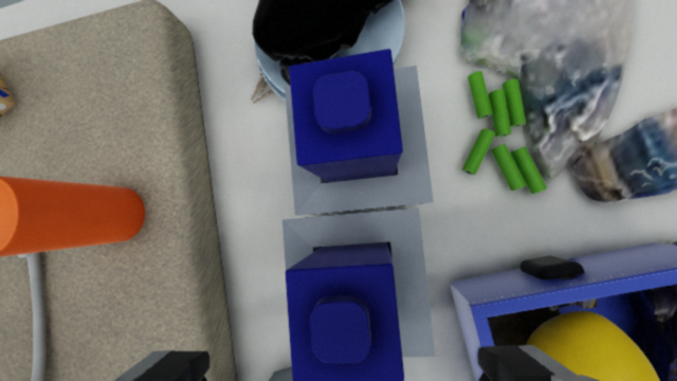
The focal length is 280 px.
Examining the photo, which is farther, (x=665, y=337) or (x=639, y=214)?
(x=639, y=214)

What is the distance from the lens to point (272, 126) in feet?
0.926

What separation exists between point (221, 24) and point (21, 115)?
0.212 metres

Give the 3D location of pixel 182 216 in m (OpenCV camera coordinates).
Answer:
(-0.134, 0.022, 0.239)

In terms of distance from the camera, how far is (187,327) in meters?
0.230

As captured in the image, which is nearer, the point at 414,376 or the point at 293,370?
the point at 293,370

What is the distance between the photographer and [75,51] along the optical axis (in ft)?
0.870

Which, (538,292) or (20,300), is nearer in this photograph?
(538,292)

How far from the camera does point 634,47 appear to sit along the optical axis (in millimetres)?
240

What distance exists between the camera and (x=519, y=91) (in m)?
0.240

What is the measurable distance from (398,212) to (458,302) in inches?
4.32

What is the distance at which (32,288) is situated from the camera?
0.245 metres

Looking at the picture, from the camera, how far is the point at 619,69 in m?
0.235

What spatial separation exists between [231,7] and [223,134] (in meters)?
0.138

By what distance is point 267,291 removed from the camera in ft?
0.889

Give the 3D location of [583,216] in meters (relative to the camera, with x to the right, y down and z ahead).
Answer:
(0.209, 0.022, 0.237)

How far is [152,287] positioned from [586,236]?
1.218 feet

